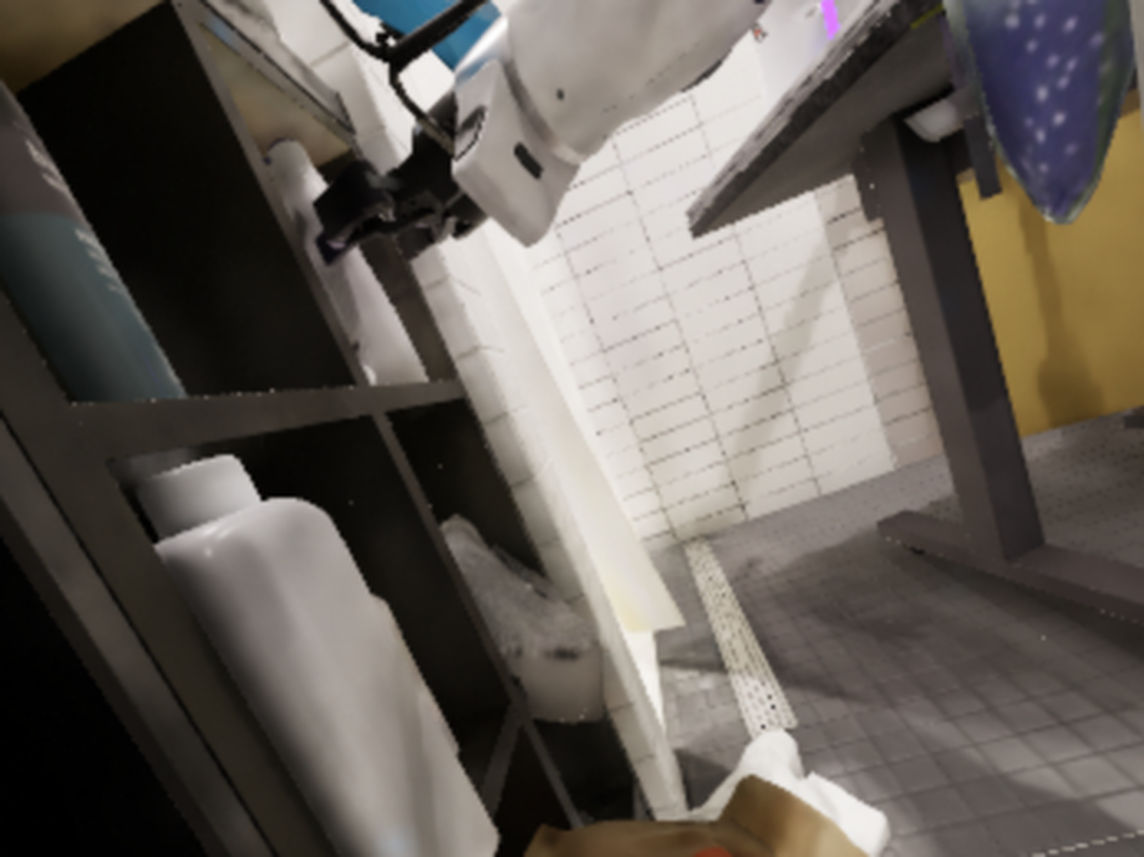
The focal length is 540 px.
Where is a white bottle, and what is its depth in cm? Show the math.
Pixel: (407, 848)
Opposite edges: (283, 762), (417, 682)
Size in the image = √((417 − 283)² + (762 − 682)²) = 156 px
Real size ≈ 5.8 cm
Depth = focal length × real size ÷ size in the image = 540 × 5.8 ÷ 156 = 20.1 cm
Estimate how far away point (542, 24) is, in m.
0.28
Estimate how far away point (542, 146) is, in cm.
32.2
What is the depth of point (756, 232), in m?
1.50
